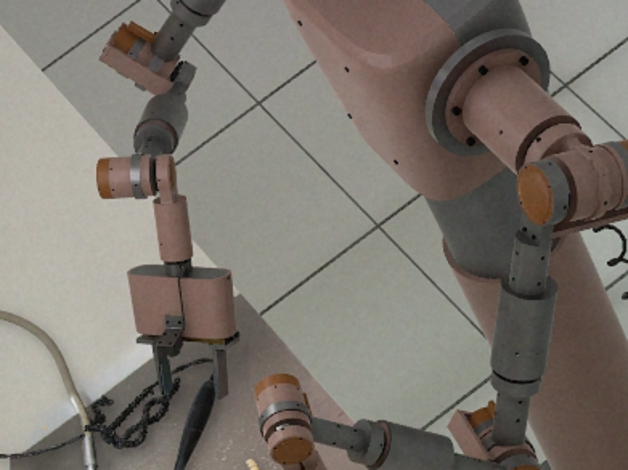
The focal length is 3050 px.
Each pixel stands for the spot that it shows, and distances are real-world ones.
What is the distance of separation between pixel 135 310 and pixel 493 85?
0.690 meters

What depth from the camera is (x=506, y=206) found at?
3891 millimetres

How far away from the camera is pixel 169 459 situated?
4.039 meters

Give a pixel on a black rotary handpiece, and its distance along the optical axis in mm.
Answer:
(206, 398), 4046 mm

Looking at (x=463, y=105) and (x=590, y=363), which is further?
(x=590, y=363)

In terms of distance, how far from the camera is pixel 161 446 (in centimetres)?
405.7

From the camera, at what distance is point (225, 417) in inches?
159.45

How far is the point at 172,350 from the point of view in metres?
3.938

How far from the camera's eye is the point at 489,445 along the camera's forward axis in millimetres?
3599

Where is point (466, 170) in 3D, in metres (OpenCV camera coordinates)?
(0.187, -0.079, 3.728)

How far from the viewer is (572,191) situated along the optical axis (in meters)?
3.416

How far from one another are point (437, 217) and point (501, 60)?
43.8cm

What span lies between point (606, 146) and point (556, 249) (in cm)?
54.5

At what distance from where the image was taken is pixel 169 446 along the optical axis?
13.295ft

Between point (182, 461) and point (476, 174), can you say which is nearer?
point (476, 174)

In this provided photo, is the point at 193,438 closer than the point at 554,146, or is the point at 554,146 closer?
the point at 554,146

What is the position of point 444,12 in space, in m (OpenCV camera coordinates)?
(0.152, -0.260, 3.553)

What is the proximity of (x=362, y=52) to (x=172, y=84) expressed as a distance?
2.162 feet
